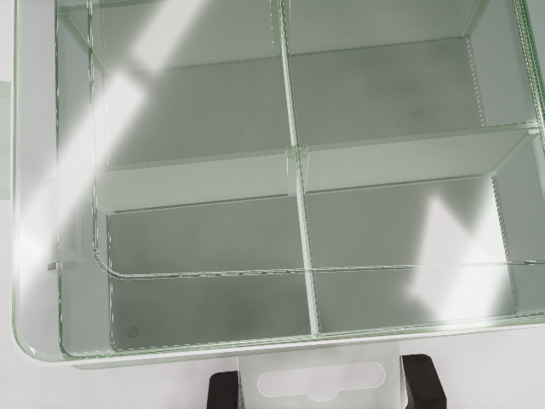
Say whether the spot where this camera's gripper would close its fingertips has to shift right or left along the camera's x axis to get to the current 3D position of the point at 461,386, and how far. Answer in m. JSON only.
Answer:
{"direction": "right", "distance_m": 0.044}

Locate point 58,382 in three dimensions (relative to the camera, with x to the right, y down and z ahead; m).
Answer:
(-0.066, 0.055, 0.200)

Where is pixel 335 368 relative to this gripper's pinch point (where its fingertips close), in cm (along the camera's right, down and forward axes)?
(0.6, -0.1, 3.0)

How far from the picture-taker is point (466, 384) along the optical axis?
0.637 ft

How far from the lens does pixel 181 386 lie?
0.198m

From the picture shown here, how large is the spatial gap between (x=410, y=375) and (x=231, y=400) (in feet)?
0.146

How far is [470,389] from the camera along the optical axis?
194 millimetres

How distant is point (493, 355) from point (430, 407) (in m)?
0.053

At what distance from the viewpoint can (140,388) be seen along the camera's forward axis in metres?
0.199

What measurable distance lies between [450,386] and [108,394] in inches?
4.07

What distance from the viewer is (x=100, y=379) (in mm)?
200

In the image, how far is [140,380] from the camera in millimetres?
199

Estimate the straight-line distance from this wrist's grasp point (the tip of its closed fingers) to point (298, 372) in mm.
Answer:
31

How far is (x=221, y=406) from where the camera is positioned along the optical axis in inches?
6.15

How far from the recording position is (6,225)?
0.213 metres

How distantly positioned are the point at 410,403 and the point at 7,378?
124 millimetres

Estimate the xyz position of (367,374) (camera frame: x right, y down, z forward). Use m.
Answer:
(0.029, 0.051, 0.196)

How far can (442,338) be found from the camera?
19.8cm

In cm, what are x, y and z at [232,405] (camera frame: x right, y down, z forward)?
(-1.0, 4.8, 15.6)
